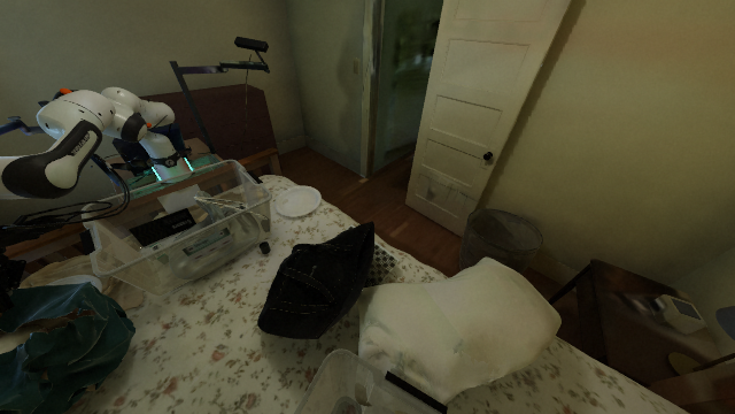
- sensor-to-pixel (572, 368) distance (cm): 73
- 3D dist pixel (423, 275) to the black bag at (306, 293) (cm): 50
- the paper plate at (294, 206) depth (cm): 123
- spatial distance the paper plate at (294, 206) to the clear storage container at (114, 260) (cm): 68
